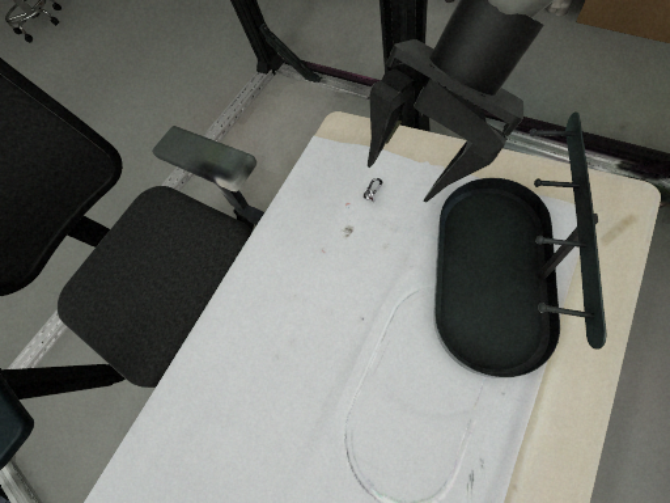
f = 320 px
(1) Range to pixel <474, 198>, in centimeters? No need to be exact. Reply in plain English.
Solution: About 53 cm.
(2) how far away is the black peg stand at <501, 335> from the camera in this shot
In centimeters, please. No need to be exact. Reply in plain English.
Solution: Roughly 44 cm from the viewpoint.
(3) How much extra distance from the camera does pixel <182, 341> have compared with pixel <487, 157>, in centimeters? No need to be exact. Reply in plain English.
Solution: Estimated 53 cm.
(4) Is pixel <647, 84> nearer the camera than pixel <423, 346>, or is it the reverse? Reply in plain English.
Solution: The closer one is pixel <423, 346>.
(5) is pixel <255, 28> nearer to camera compared to pixel <571, 118>
Solution: No.
(6) Measure the straight-line distance from pixel <487, 157> to the black peg stand at <501, 335>. In centimeters, please. No need to be exact. Reply in plain English.
Solution: Looks like 30 cm.
(7) Find the distance between pixel <182, 341> and pixel <647, 84>. In centimeters, please. No need to be exact. Reply in plain English.
Solution: About 188 cm, straight-line.
